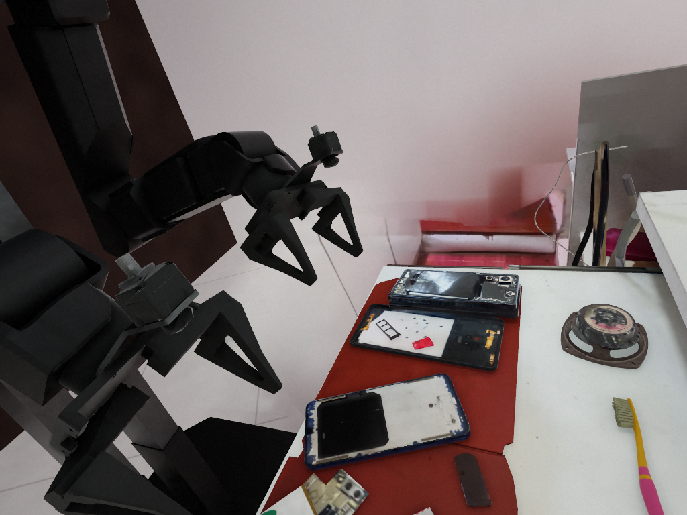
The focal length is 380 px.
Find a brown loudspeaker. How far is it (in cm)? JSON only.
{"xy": [620, 330], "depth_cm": 38.8}
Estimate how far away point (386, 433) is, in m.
0.372
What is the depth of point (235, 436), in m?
1.098
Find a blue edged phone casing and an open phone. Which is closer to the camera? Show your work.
Blue edged phone casing: at (364, 436), depth: about 37.4 cm
Open phone: at (502, 290), depth: about 49.9 cm
Depths: 37.4 < 49.9
Closer: blue edged phone casing
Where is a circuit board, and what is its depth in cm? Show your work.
Location: (338, 493)
Endpoints: (311, 475), (353, 513)
Apparent size = sqrt((353 - 311)^2 + (513 - 475)^2) = 57 px
Physical size: about 5.2 cm
Distance = focal length * physical size / apparent size = 380 * 5.2 / 57 = 34.7 cm
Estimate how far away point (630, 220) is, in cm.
46.5
